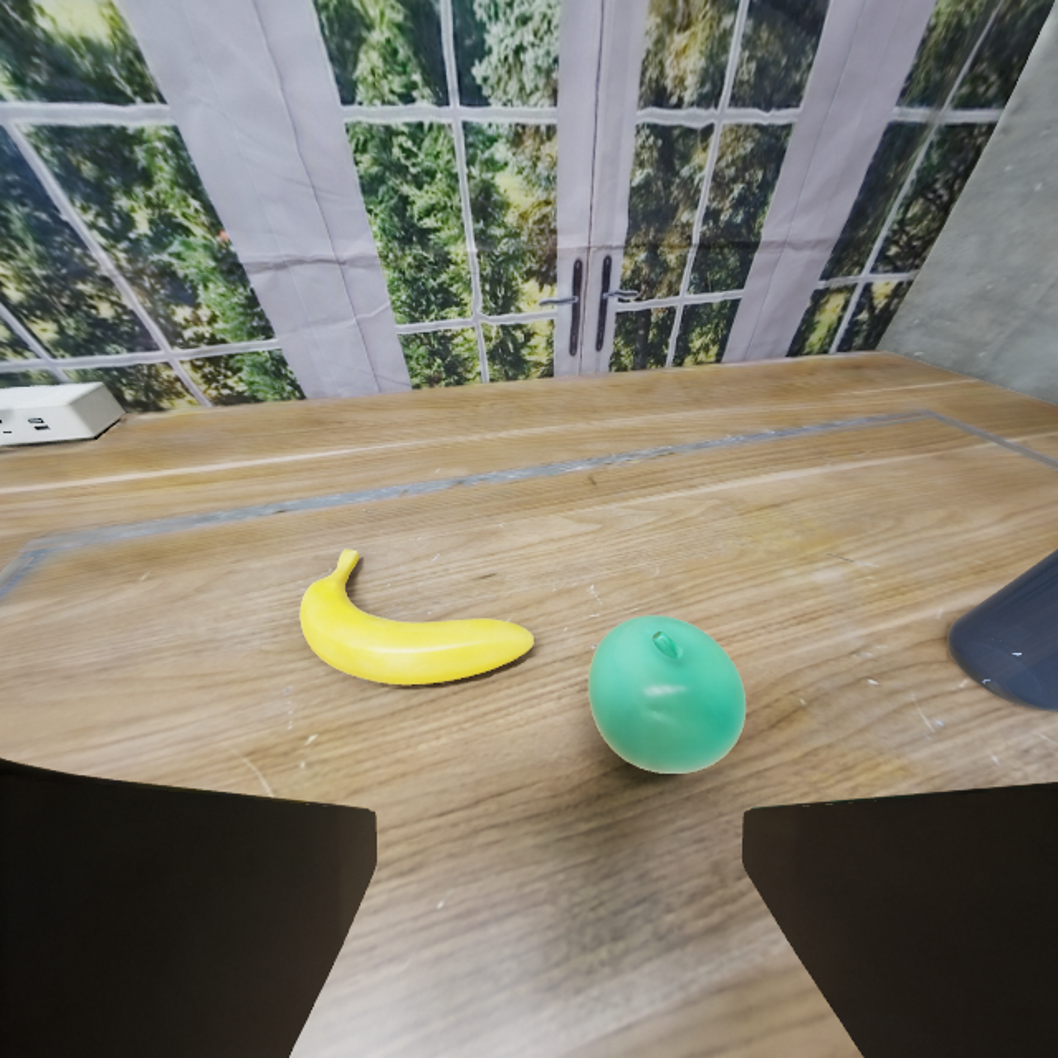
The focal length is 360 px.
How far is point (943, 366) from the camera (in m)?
0.677
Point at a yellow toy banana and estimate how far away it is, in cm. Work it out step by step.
Location: (503, 642)
Opposite edges: (306, 591), (483, 672)
Size in the image = sqrt((483 - 306)^2 + (672 - 591)^2) = 195 px
Real size: about 12.9 cm
Depth = focal length * real size / size in the image = 360 * 12.9 / 195 = 23.8 cm
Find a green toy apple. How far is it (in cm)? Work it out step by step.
Location: (655, 721)
Opposite edges: (588, 694), (745, 694)
Size in the image = 745 - 588 = 157 px
Real size: about 6.7 cm
Depth = focal length * real size / size in the image = 360 * 6.7 / 157 = 15.4 cm
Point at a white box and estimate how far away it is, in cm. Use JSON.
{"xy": [91, 419], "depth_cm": 43.9}
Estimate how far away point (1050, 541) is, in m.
0.327
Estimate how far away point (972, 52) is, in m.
0.503
